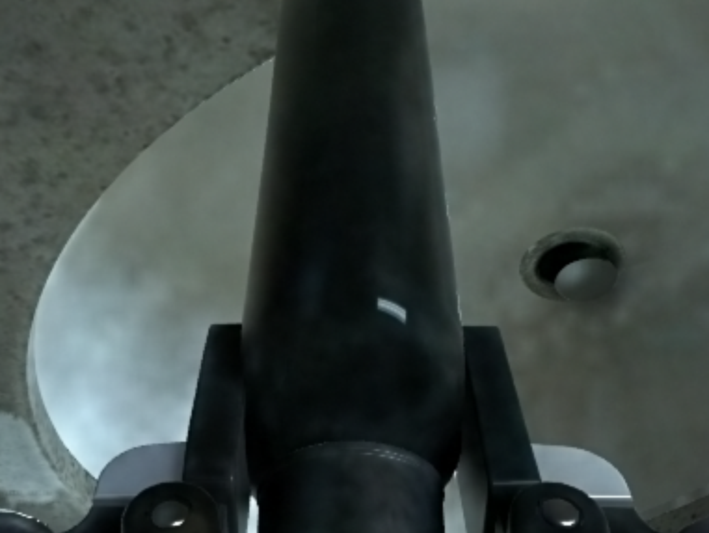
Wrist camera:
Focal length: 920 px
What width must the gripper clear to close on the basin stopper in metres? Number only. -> 0.04
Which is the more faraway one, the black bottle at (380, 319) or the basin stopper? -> basin stopper
